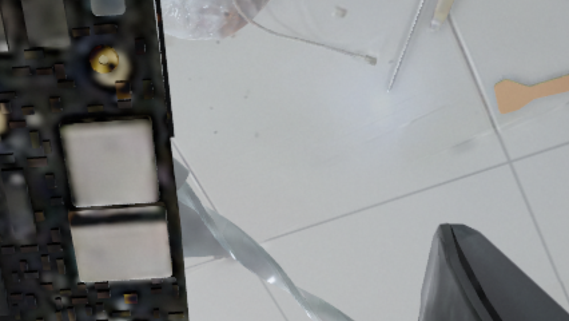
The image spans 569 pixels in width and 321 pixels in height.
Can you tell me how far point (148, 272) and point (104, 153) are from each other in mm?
23

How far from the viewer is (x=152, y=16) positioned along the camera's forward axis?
0.393ft

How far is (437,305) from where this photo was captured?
83mm

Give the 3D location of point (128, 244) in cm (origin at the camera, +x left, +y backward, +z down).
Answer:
(2.4, -13.7, 1.3)

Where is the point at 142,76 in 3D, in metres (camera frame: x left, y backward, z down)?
(0.020, -0.124, -0.012)

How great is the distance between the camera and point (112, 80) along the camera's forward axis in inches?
4.89

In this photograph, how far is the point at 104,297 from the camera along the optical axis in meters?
0.143

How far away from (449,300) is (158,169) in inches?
2.50

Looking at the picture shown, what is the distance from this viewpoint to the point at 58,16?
0.386 feet

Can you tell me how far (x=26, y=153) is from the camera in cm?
12.9

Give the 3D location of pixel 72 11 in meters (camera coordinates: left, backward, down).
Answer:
(0.028, -0.118, -0.020)

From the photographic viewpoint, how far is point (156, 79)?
125 mm

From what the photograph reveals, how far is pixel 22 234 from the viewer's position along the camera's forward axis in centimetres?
13.5

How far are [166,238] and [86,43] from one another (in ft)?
0.111

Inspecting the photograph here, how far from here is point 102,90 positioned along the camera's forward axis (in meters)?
0.125
